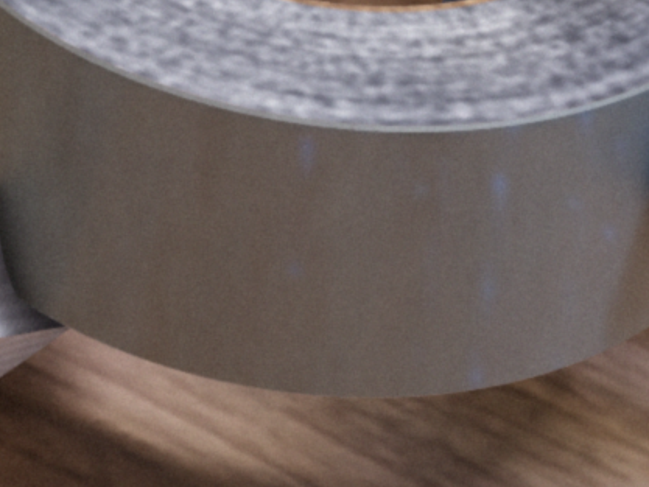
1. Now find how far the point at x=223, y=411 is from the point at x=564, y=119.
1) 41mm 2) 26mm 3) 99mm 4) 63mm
3
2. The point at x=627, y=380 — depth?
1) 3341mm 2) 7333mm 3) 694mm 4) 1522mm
3
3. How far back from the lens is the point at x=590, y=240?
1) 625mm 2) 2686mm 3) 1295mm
1
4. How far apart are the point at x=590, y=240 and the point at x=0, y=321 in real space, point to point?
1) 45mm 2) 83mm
2
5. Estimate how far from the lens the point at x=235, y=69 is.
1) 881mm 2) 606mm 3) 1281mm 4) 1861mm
2
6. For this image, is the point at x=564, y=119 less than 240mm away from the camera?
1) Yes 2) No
2
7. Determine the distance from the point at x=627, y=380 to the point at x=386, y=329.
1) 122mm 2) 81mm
2
